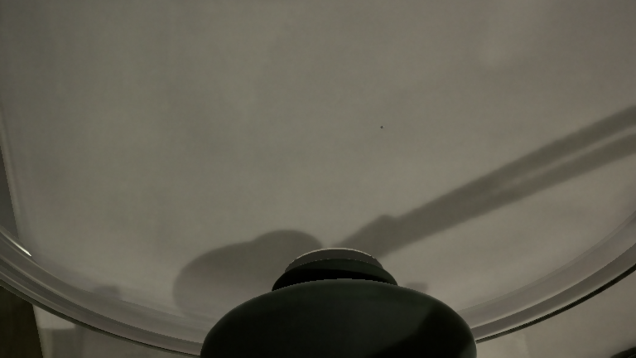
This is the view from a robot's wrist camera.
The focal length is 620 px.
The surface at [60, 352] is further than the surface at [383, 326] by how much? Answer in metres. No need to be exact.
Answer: Roughly 0.12 m farther from the camera.
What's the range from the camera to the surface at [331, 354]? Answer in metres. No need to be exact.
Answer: Maybe 0.10 m.
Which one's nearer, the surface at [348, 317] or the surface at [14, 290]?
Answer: Pretty sure it's the surface at [348, 317].
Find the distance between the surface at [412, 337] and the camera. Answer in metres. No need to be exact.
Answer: About 0.10 m.
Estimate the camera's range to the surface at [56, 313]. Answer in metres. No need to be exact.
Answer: 0.18 m from the camera.
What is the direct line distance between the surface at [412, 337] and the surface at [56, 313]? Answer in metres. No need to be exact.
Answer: It's about 0.12 m.
